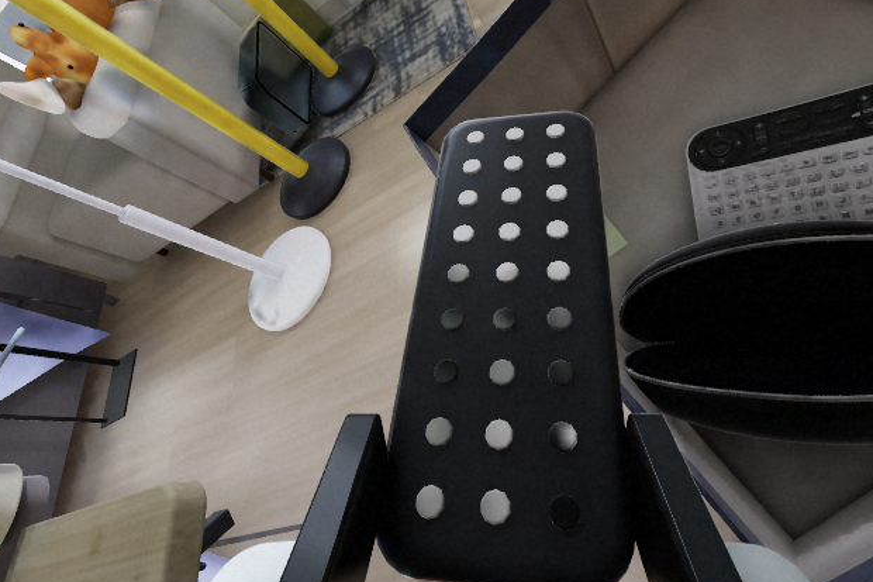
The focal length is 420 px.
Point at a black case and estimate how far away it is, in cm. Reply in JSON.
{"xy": [806, 367], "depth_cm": 21.9}
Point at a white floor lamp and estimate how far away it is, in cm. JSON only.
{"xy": [280, 300], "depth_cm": 139.7}
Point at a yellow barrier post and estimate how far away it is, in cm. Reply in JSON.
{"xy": [297, 199], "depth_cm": 154.7}
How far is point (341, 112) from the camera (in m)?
1.694
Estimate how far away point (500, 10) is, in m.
1.471
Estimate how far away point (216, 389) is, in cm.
144.4
